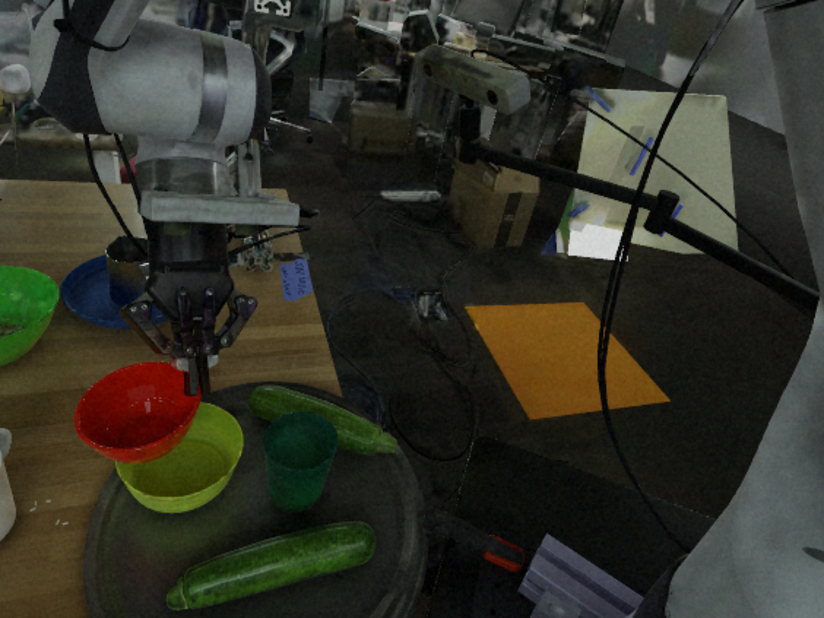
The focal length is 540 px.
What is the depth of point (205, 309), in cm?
53.4
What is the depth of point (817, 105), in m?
0.181
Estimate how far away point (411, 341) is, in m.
2.014
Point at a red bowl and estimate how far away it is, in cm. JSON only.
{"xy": [145, 422], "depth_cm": 55.0}
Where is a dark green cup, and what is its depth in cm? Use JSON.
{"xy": [294, 443], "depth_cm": 59.0}
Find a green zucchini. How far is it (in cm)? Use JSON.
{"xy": [238, 571], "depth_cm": 47.3}
